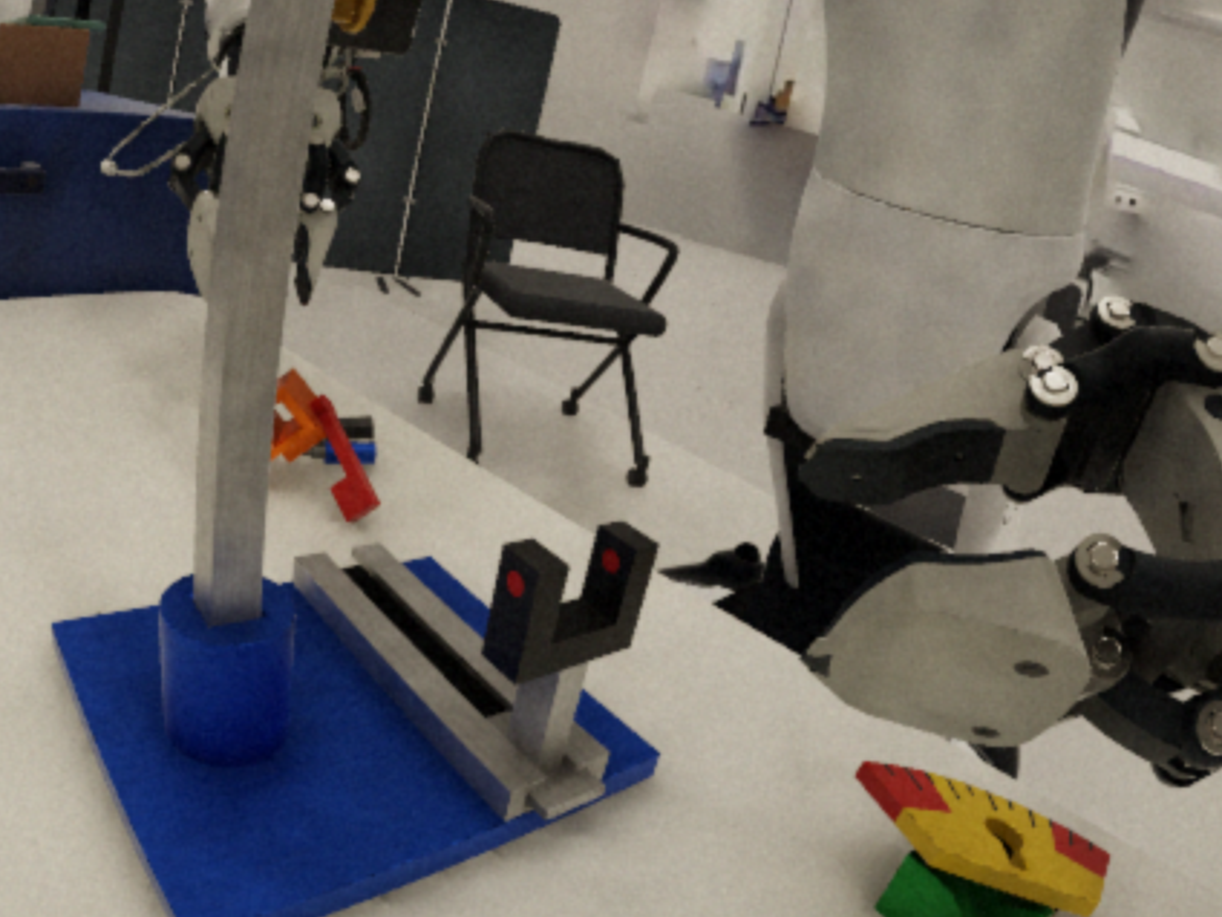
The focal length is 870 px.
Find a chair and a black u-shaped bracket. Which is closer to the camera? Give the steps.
Chair: pixel (618, 315), depth ≈ 218.4 cm
Black u-shaped bracket: pixel (598, 618), depth ≈ 22.1 cm
Comparison: 22.1 < 218.4
Answer: black u-shaped bracket
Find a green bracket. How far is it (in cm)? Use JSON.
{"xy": [981, 915], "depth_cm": 20.6}
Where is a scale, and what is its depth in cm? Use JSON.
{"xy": [961, 820], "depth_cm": 21.5}
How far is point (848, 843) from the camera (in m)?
0.245
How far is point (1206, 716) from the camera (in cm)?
10.6
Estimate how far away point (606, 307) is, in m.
2.179
